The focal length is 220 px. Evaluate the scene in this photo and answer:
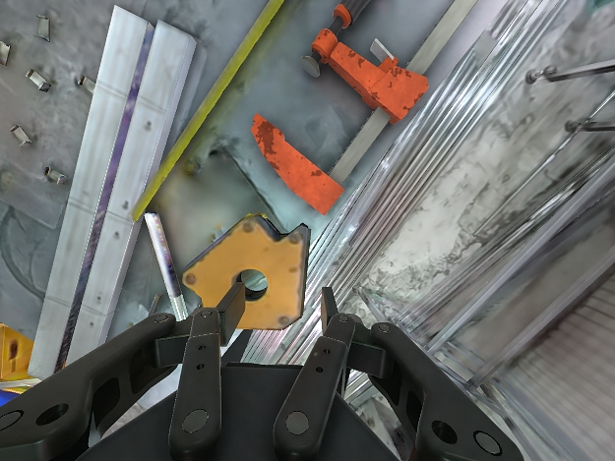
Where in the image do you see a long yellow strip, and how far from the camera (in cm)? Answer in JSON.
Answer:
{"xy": [245, 46], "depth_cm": 17.1}

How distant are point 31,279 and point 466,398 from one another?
35.5 cm

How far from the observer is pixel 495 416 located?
1132mm

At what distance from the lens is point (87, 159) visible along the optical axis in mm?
184

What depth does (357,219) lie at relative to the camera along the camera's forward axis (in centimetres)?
104.5

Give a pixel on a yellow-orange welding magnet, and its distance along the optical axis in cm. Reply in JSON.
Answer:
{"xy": [281, 266], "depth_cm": 19.4}

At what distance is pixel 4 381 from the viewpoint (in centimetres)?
95.0

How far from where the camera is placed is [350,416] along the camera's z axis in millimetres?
66

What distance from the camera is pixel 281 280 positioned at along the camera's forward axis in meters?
0.196

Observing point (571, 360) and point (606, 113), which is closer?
point (606, 113)

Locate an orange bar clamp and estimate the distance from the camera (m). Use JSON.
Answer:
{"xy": [392, 81], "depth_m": 0.164}

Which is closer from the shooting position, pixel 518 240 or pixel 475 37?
pixel 475 37

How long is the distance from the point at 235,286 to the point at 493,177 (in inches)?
49.94

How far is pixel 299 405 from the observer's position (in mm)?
60

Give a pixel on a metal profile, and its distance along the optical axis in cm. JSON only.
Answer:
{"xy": [136, 158], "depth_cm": 18.4}

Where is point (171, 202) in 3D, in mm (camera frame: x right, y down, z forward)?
(-123, -25, 201)

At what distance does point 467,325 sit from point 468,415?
141.2 cm

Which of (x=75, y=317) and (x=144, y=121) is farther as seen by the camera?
(x=75, y=317)

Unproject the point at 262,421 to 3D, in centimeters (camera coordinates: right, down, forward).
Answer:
(-1.3, 5.4, 6.3)

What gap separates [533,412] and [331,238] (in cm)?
121.3

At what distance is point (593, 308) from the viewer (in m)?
1.080
